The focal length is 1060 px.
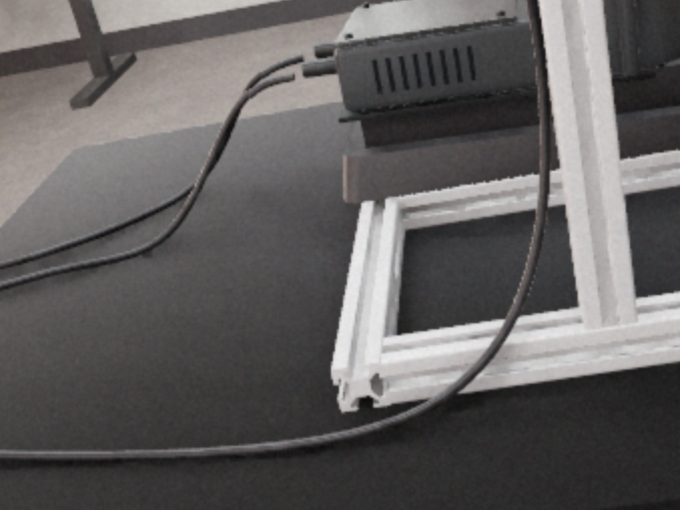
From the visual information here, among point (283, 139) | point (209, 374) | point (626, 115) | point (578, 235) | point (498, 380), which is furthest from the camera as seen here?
point (283, 139)

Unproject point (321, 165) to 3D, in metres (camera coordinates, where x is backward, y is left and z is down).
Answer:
(-0.686, 0.011, -0.058)

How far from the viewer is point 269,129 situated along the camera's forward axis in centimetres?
78.4

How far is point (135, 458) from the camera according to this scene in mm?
413

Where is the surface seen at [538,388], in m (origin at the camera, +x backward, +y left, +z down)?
(-0.398, -0.076, 0.051)

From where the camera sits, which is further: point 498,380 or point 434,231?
point 434,231

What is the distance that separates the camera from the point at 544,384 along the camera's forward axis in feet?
1.310

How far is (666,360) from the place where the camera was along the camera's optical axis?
0.392 m

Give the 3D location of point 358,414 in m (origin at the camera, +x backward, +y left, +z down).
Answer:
(-0.410, -0.007, 0.062)

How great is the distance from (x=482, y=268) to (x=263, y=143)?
29.5 centimetres

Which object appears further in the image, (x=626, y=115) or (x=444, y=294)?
(x=626, y=115)

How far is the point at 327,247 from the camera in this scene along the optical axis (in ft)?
1.848

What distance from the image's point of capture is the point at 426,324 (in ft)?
1.520

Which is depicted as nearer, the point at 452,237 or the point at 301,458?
the point at 301,458

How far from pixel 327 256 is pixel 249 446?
6.79 inches

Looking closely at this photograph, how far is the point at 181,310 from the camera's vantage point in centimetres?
53.3

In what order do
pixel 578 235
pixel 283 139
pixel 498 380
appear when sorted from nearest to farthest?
pixel 578 235 → pixel 498 380 → pixel 283 139

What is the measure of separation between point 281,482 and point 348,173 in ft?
0.718

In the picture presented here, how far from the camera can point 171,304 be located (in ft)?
1.778

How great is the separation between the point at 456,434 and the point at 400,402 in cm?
3.4

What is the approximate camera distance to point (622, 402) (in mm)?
377

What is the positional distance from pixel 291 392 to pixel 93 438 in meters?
0.083

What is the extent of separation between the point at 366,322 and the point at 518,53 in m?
0.173
